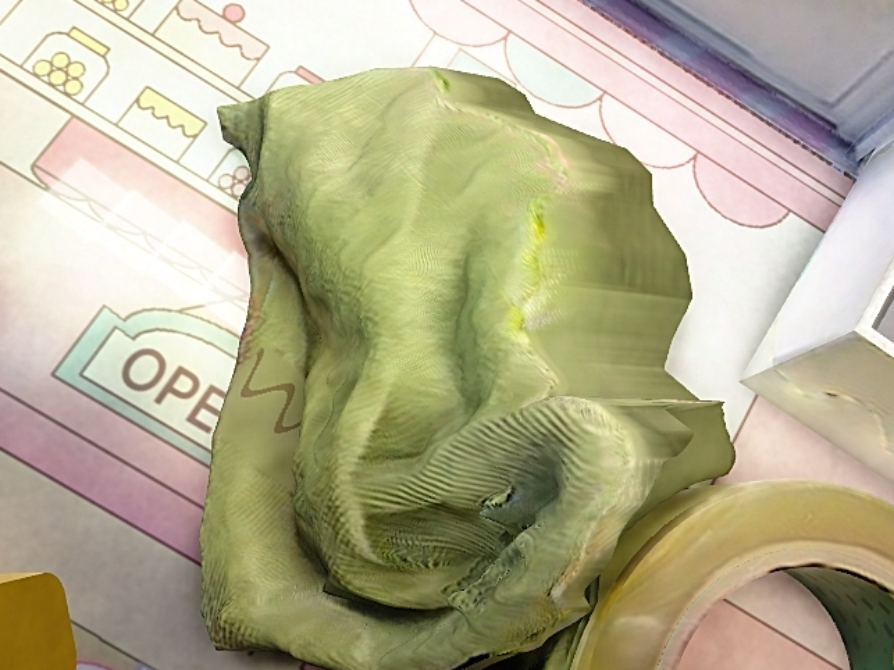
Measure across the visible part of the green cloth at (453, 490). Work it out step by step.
Actual size ≈ 12.0 cm
Endpoints: (208, 480), (667, 499)
Size in the image = sqrt((667 - 208)^2 + (499 - 480)^2) = 459 px
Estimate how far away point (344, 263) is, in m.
0.175
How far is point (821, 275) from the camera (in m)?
0.218
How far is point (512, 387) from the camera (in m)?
0.165
